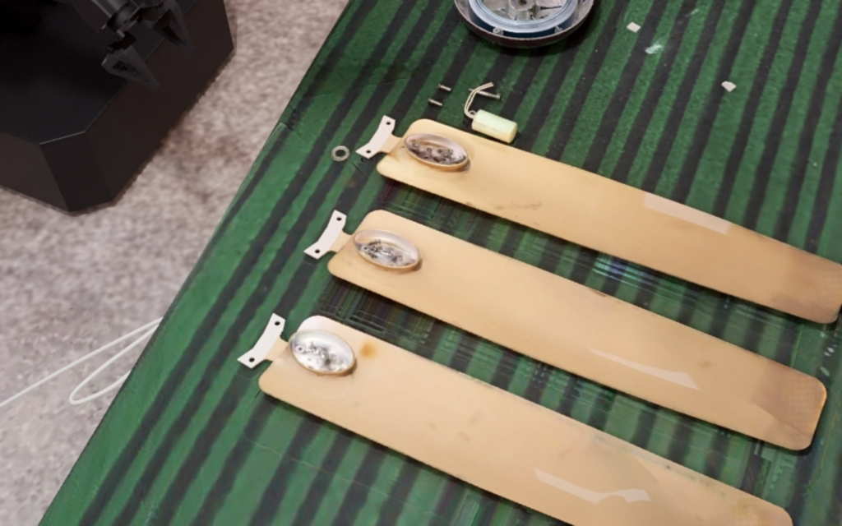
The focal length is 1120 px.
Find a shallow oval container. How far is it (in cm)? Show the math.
Position in the image: (407, 255)
Opposite edges: (352, 238), (419, 260)
Size in the image = sqrt((419 - 352)^2 + (260 - 238)^2) = 71 px
Physical size ≈ 8.8 cm
Distance from the camera = focal length * physical size / size in the image = 1120 * 8.8 / 71 = 138.8 cm
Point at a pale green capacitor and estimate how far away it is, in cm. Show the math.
Position in the image: (508, 127)
Opposite edges: (474, 118), (515, 134)
Size in the image = sqrt((515 - 474)^2 + (134 - 118)^2) = 44 px
Physical size ≈ 5.8 cm
Distance from the camera = focal length * physical size / size in the image = 1120 * 5.8 / 44 = 147.6 cm
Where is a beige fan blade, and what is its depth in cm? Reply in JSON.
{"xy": [627, 233], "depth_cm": 136.9}
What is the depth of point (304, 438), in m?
1.227
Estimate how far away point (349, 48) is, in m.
1.575
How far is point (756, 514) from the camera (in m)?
1.160
